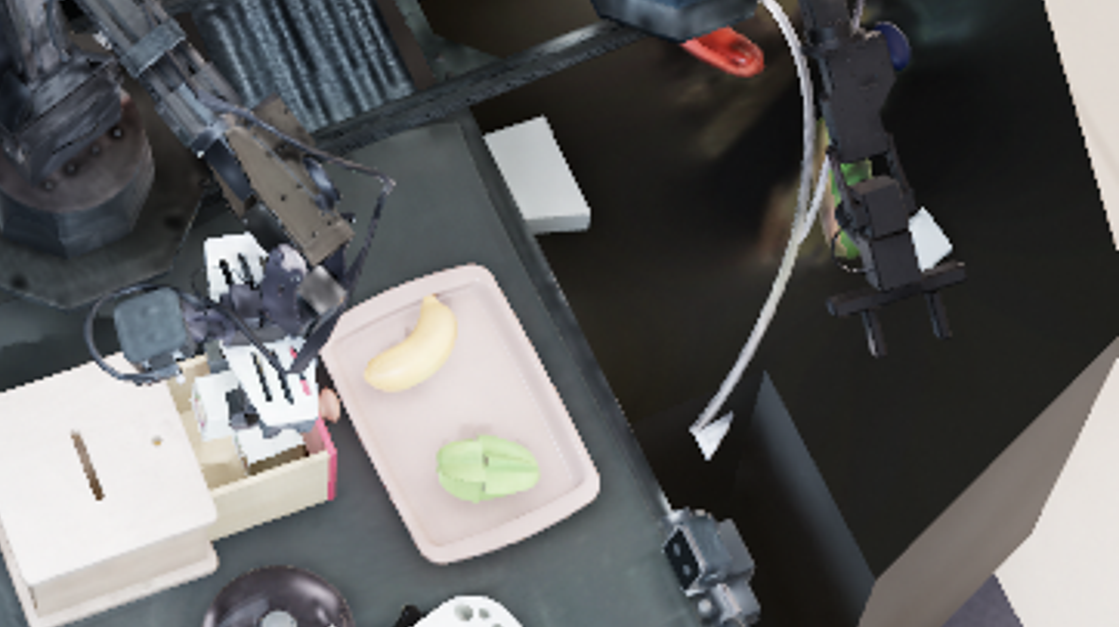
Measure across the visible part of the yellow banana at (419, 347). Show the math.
Actual size ≈ 8.1 cm
Edges: (383, 390), (451, 311)
Size in the image = √((451 − 383)² + (390 − 311)²) = 104 px
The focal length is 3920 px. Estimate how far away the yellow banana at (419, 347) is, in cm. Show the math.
Depth = focal length × actual size / size in the image = 3920 × 8.1 / 104 = 305.3 cm
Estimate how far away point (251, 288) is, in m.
2.710
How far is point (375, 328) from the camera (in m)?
3.015
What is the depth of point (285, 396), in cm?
275.6
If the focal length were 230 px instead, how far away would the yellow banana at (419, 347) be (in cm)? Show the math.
Depth = focal length × actual size / size in the image = 230 × 8.1 / 104 = 17.9 cm
